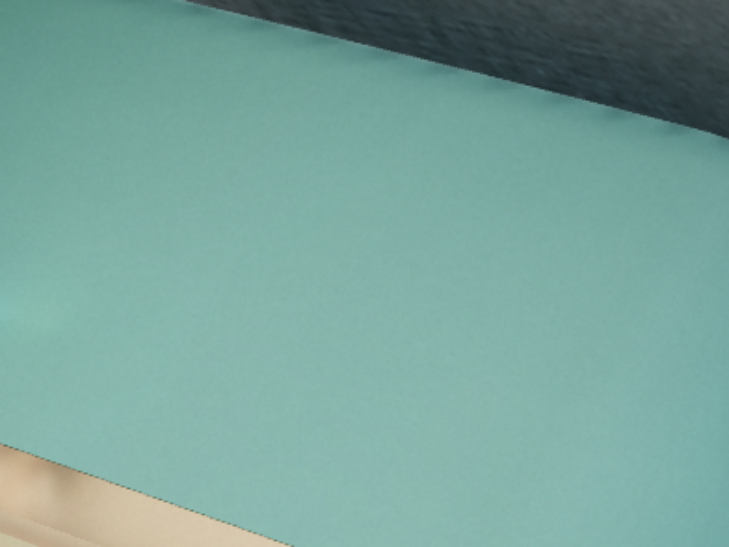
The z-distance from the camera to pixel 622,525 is 43.8cm.
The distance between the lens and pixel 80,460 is 47.0cm.
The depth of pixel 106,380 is 47.6cm.
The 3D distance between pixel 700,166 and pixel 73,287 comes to 11.3cm.
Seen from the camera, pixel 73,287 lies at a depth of 48.8cm.
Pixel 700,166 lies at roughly 46.0cm from the camera.
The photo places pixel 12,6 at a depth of 52.5cm.
